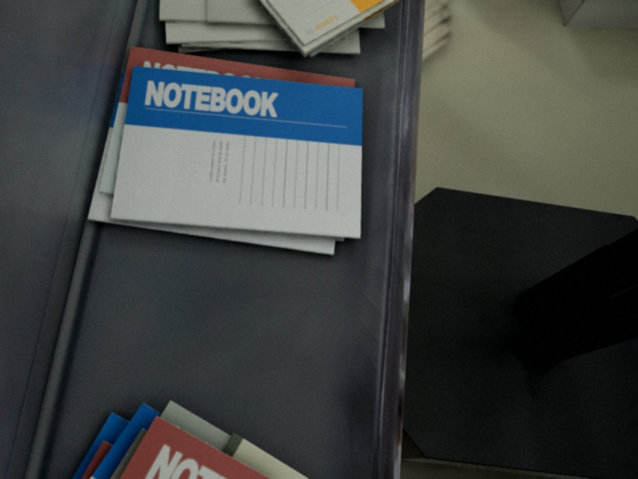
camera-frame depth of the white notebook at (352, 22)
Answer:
Approximately 717 mm
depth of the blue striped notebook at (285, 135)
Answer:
Approximately 686 mm
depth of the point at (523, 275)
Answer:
Approximately 1496 mm
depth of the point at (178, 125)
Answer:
Approximately 673 mm
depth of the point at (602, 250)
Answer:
Approximately 1163 mm
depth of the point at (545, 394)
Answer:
Approximately 1413 mm
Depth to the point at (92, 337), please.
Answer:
Approximately 611 mm
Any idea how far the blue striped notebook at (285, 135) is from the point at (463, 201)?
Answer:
Approximately 927 mm
